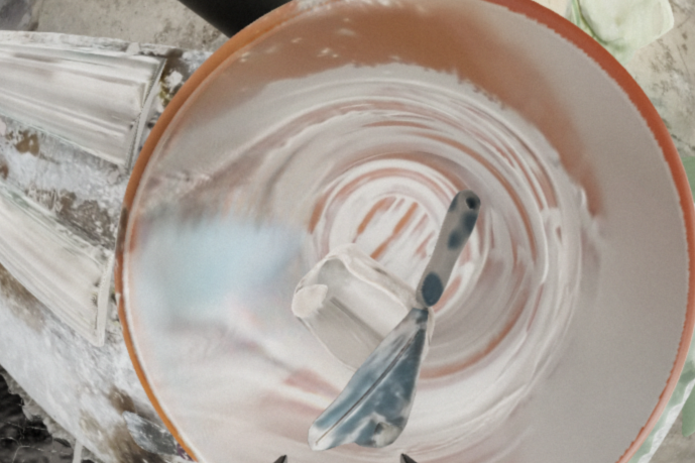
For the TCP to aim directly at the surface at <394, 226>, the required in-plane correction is 5 cm to the right and 12 cm up.
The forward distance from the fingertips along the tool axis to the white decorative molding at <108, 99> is 17 cm.
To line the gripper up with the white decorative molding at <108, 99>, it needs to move 25 cm to the left.
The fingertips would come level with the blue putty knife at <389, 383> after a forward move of 6 cm.
